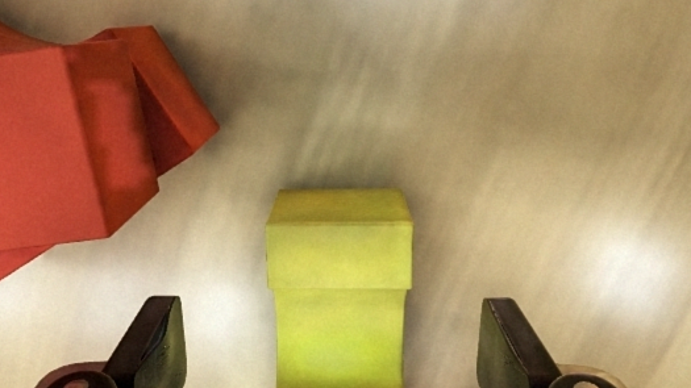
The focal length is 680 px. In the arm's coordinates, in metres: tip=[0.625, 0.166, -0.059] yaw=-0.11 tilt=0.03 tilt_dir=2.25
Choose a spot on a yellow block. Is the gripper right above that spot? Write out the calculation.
Yellow block: pixel (337, 271)
Where the gripper would land: (332, 287)
Gap right in the image ~ 0.001 m
Gap up in the image ~ 0.008 m
Image right, in the arm's axes = (cos(yaw), sin(yaw)) = (cos(-0.11), sin(-0.11)) = (0.994, -0.110)
Image up, in the arm's axes = (-sin(yaw), cos(yaw)) = (0.110, 0.994)
Move = gap right * image right + gap up * image up = 0.001 * (0.994, -0.110) + 0.008 * (0.110, 0.994) = (0.002, 0.008) m
Goal = tip + move = (0.625, 0.166) + (0.002, 0.008) = (0.627, 0.174) m
Distance to move = sqrt(0.002**2 + 0.008**2) = 0.008 m
Lined up (within 0.02 m)? 0.008 < 0.02, so yes
